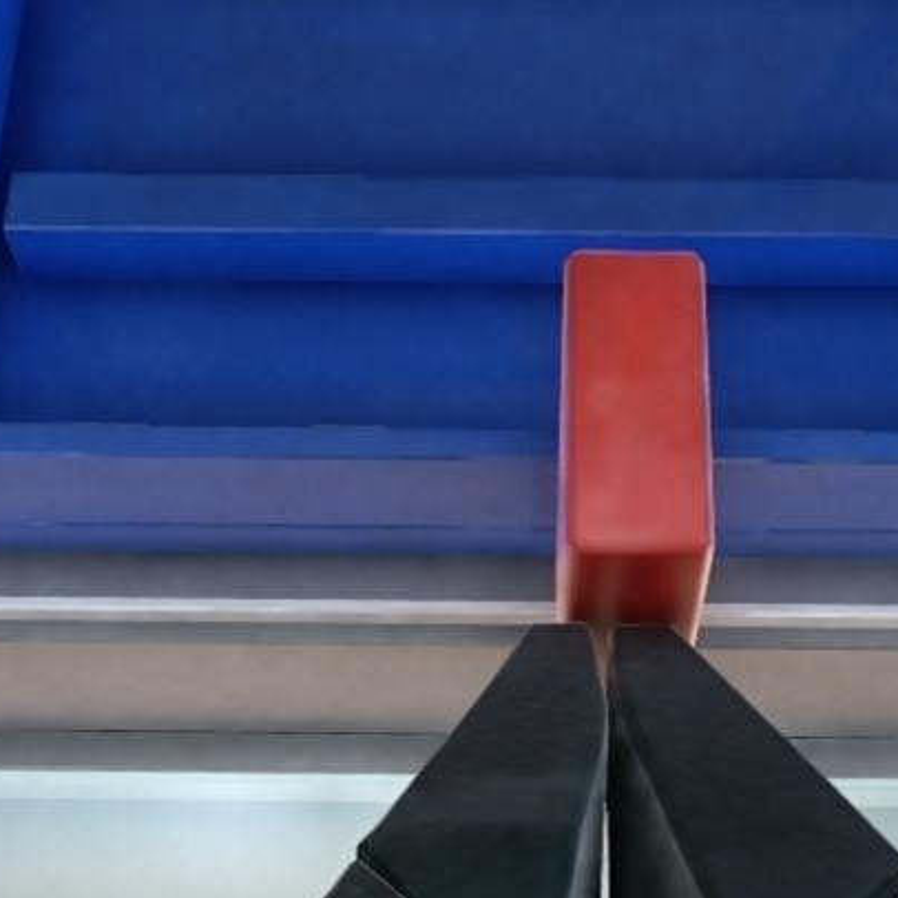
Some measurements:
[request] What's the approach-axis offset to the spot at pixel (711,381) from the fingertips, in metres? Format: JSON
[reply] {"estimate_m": 0.045}
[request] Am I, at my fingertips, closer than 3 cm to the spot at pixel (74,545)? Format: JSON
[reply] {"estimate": false}
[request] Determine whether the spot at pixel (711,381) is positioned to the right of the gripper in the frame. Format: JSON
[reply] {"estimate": true}
